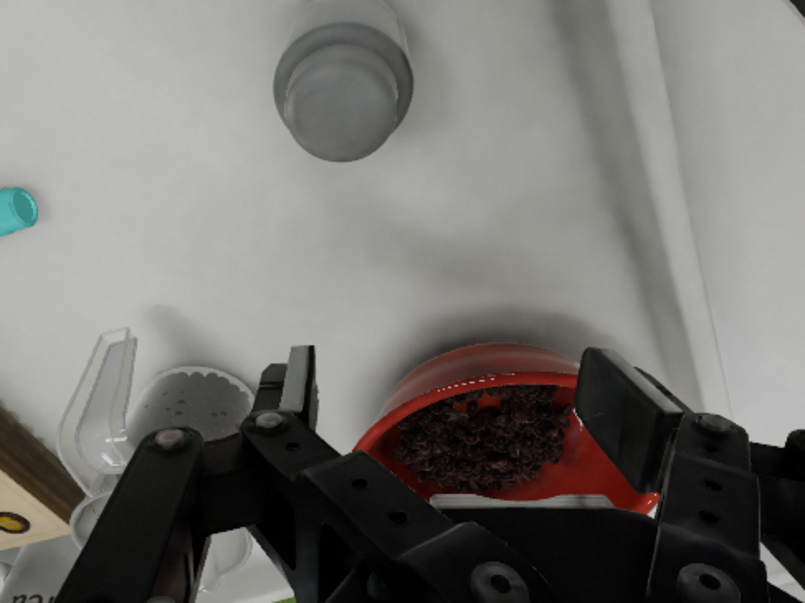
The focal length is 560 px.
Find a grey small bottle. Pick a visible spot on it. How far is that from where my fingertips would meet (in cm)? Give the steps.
Where the fingertips would meet: pixel (441, 363), depth ~ 16.8 cm
Grey small bottle: pixel (336, 93), depth ~ 15.0 cm
Ahead = object depth - fingertip depth = 15.0 - 16.8 = -1.8 cm
Right of the fingertips ~ -3.1 cm
Down from the fingertips ~ -7.5 cm
Total distance = sqrt(ahead**2 + right**2 + down**2) = sqrt((-1.8)**2 + (-3.1)**2 + (-7.5)**2) = 8.3 cm
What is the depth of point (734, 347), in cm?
30.3
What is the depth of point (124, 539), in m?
0.082
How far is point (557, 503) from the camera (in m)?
0.094
